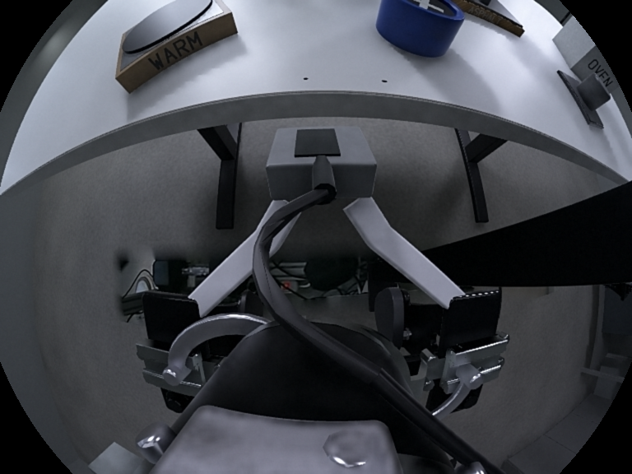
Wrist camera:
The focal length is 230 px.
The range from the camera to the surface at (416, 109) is 12.7cm.
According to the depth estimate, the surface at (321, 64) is 12.1cm from the camera.
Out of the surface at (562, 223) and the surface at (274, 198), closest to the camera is the surface at (274, 198).
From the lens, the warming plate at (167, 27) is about 10.1cm away.
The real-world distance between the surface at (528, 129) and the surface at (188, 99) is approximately 25.6cm.
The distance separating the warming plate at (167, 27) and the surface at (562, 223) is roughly 33.5cm.
